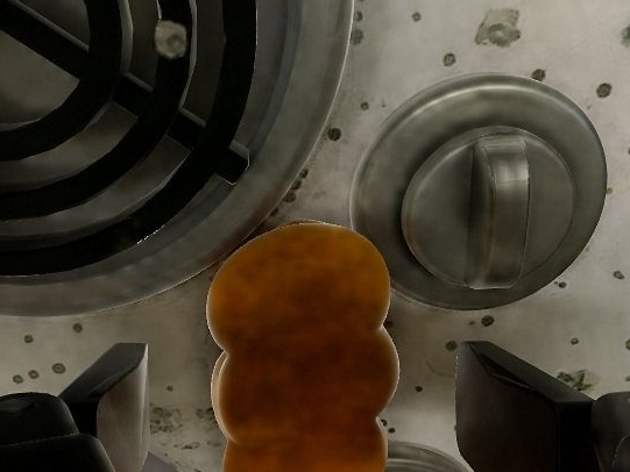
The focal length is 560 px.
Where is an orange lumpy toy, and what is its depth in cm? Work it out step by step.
Location: (276, 420)
Edges: (215, 363), (396, 353)
Span in the image = sqrt((396 - 215)^2 + (363 - 353)^2) = 181 px
Real span ≈ 3.9 cm
Distance = focal length * real span / span in the image = 560 * 3.9 / 181 = 12.1 cm
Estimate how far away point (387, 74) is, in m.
0.115
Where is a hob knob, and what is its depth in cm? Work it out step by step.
Location: (479, 228)
Edges: (421, 264), (556, 151)
Span in the image = sqrt((556 - 421)^2 + (264 - 151)^2) = 176 px
Real span ≈ 3.4 cm
Distance = focal length * real span / span in the image = 560 * 3.4 / 176 = 10.8 cm
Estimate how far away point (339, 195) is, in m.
0.124
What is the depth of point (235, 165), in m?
0.103
